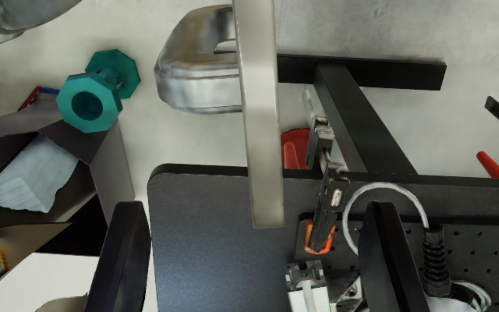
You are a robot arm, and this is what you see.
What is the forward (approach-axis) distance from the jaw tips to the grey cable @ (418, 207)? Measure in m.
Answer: 0.185 m forward.
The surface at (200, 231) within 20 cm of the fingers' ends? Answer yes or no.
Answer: no
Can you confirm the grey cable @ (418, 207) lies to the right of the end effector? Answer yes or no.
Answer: yes
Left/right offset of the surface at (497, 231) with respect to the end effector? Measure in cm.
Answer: About 25.6 cm to the right, I think.
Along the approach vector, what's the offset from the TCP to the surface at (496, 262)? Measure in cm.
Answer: About 18.2 cm, forward only.
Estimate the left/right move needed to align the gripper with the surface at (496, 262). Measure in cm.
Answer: From here, 26.6 cm to the right.
